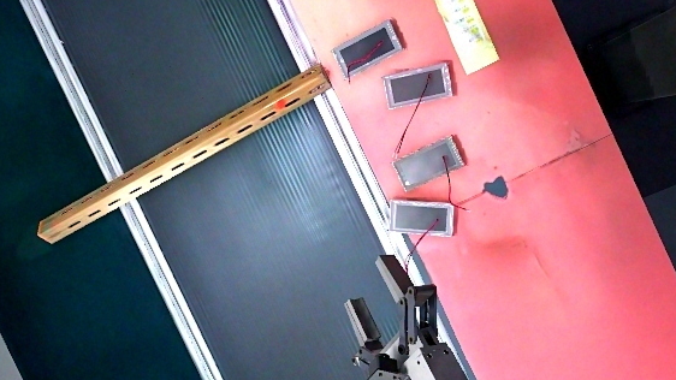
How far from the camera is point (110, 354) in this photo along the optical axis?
1027 mm

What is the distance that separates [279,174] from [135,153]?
0.953ft

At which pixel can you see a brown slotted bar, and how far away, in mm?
[206, 138], 914 mm

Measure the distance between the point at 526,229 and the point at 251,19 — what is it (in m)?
0.609

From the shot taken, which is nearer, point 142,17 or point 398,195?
point 398,195

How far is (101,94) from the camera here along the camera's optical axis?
3.195 ft

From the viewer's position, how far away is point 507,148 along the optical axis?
841 millimetres

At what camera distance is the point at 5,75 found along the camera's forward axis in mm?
1001

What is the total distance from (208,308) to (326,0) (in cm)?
61.7

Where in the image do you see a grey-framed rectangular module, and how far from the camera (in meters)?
(360, 49), 0.854 meters

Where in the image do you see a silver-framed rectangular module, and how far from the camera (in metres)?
(432, 160), 0.852 metres

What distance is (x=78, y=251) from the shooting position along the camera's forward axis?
101.5 cm

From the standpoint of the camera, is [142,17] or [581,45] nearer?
[142,17]

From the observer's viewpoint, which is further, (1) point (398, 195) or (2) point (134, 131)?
(2) point (134, 131)

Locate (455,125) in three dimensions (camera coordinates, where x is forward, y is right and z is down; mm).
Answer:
(853, 201, -110)

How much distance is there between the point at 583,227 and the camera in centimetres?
83.3

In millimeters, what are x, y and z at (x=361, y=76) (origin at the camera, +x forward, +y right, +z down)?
(873, 41, -199)

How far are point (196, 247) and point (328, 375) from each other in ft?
1.155

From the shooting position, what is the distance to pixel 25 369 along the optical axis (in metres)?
1.068

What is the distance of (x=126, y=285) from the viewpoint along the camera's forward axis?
3.291 ft
